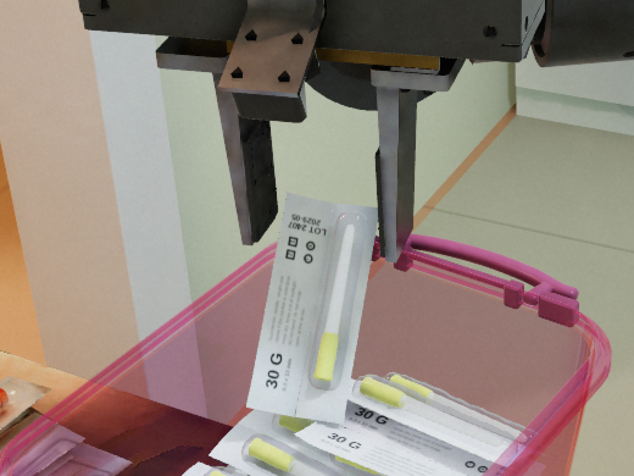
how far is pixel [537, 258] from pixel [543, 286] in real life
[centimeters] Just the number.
178
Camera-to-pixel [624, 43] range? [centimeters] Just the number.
65
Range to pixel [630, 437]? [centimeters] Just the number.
191
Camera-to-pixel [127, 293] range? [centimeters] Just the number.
171
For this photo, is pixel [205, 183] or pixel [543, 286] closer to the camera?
pixel [543, 286]
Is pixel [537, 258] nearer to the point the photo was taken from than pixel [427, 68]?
no
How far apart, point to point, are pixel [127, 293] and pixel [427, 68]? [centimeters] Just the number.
126
